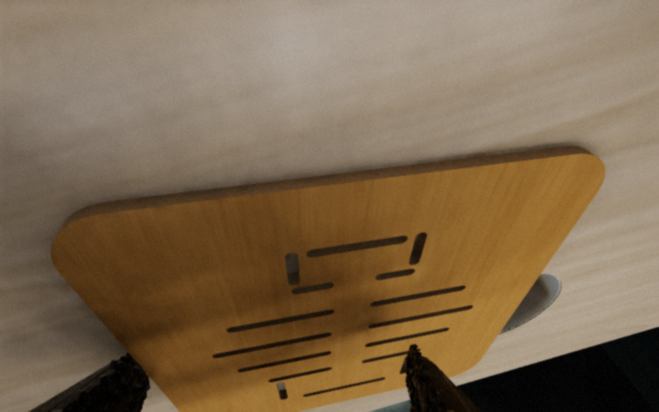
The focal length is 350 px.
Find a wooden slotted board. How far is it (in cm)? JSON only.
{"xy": [174, 283], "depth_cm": 8.8}
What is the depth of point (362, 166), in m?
0.081
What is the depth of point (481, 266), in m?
0.113
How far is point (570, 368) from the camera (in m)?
1.569
